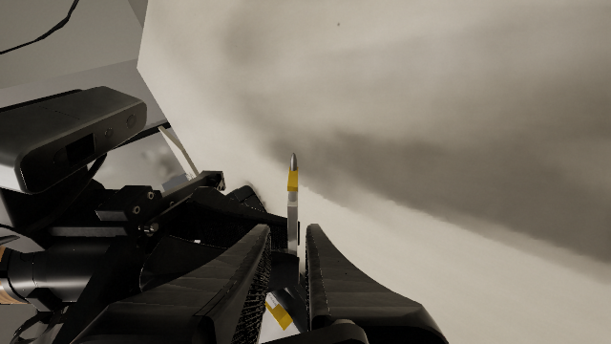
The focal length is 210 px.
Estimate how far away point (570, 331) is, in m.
0.08
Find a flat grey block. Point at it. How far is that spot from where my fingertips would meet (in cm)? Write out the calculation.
Where the fingertips would meet: pixel (289, 241), depth ≈ 10.9 cm
Flat grey block: pixel (290, 219), depth ≈ 10.8 cm
Forward = object depth − fingertip depth = 10.8 − 10.9 = -0.1 cm
Right of the fingertips ≈ 0.1 cm
Down from the fingertips ≈ -1.1 cm
Straight-line distance = √(forward² + right² + down²) = √((-0.1)² + 0.1² + (-1.1)²) = 1.1 cm
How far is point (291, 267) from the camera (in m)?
0.12
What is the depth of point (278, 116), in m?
0.17
